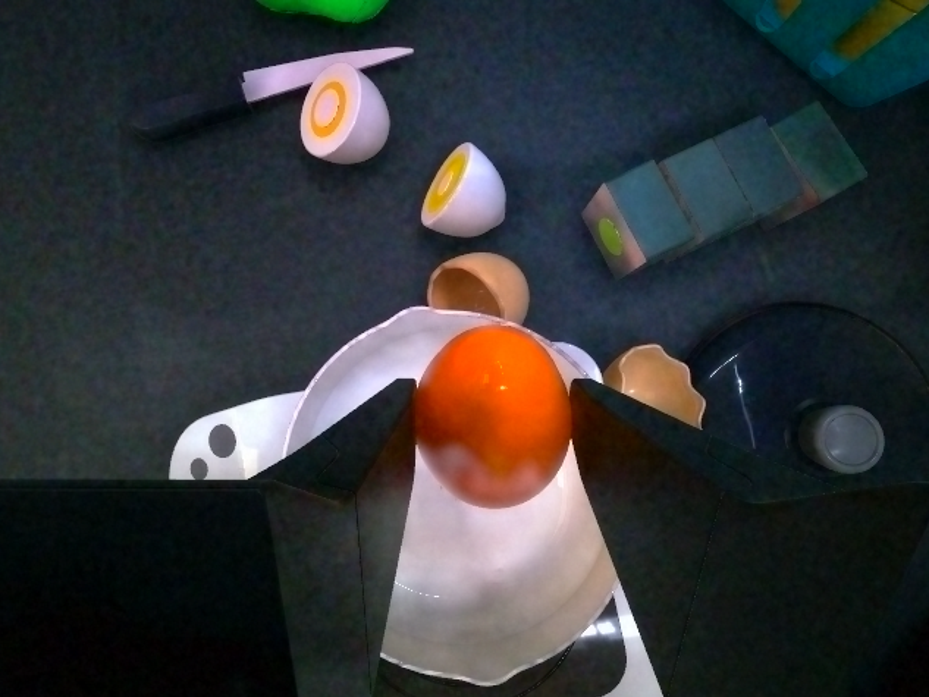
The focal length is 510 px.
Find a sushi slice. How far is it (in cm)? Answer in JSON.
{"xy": [760, 170], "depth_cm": 20.1}
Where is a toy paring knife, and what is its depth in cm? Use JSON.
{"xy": [285, 78], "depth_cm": 24.0}
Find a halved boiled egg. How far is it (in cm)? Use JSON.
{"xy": [474, 201], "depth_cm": 20.7}
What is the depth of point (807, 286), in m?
0.234
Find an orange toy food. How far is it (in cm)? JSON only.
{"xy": [474, 433], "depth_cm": 8.3}
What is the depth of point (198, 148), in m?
0.247
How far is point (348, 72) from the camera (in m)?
0.211
